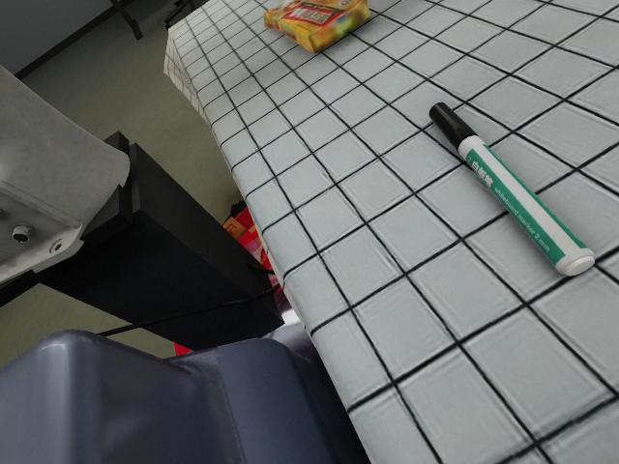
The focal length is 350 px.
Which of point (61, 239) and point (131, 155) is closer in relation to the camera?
point (61, 239)

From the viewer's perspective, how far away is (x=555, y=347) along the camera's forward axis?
0.157 metres

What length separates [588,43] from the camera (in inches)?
9.67

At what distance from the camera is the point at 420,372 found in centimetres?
17.2

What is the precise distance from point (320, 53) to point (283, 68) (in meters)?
0.045

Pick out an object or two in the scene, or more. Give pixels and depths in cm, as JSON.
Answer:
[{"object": "black marker cap", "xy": [462, 130], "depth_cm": 22.6}, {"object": "green marker", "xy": [542, 217], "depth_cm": 17.5}]

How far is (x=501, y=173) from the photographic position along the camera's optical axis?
0.650 ft

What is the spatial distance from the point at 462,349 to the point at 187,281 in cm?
36.9

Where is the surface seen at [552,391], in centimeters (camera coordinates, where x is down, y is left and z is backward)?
(6.8, -10.4, -14.9)

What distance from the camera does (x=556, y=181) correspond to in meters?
0.199

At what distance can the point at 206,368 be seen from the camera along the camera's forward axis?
0.392 meters

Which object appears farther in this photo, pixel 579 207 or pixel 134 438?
pixel 134 438

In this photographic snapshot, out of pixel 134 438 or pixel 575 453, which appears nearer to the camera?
pixel 575 453

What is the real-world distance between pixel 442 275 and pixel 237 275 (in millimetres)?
377

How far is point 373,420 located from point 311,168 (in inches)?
7.42

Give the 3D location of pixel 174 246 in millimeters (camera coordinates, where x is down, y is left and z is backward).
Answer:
(16, 158, -407)

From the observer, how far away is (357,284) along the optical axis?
21.2cm

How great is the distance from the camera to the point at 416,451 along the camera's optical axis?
0.156 m
